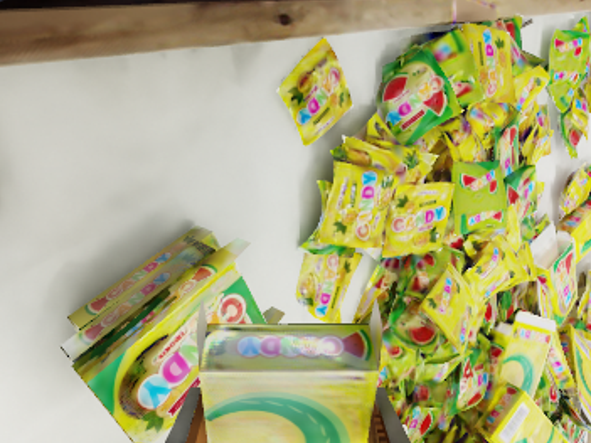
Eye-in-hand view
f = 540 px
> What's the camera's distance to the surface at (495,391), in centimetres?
53 centimetres
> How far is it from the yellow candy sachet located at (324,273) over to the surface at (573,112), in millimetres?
386 millimetres
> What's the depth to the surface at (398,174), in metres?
0.40 metres
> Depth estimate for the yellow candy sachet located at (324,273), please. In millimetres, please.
416 millimetres
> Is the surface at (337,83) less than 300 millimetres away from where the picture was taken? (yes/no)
no
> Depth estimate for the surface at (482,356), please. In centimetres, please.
54 centimetres
